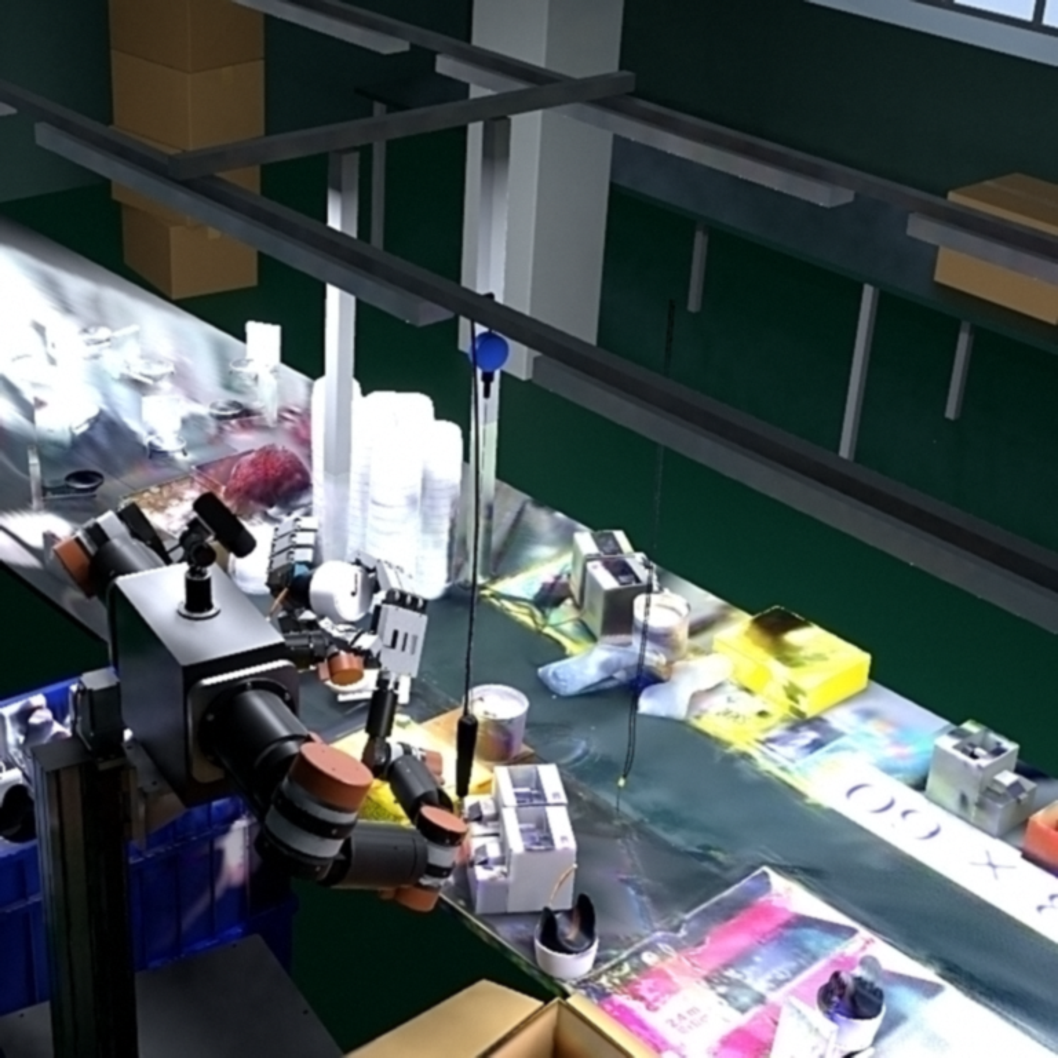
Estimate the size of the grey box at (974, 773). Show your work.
Actual size: about 22.8 cm
Opposite edges: (933, 749), (1032, 807)
Size in pixels = sqrt((1032 - 933)^2 + (807 - 749)^2) = 115 px
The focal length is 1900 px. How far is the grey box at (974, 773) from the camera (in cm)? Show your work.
Distance from the camera = focal length * actual size / size in pixels = 1900 * 22.8 / 115 = 376.7 cm
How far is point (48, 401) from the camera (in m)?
4.946
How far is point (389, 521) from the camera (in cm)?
422.8
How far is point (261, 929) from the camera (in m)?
4.074
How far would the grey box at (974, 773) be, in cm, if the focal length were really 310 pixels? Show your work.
Distance from the camera = focal length * actual size / size in pixels = 310 * 22.8 / 115 = 61.5 cm
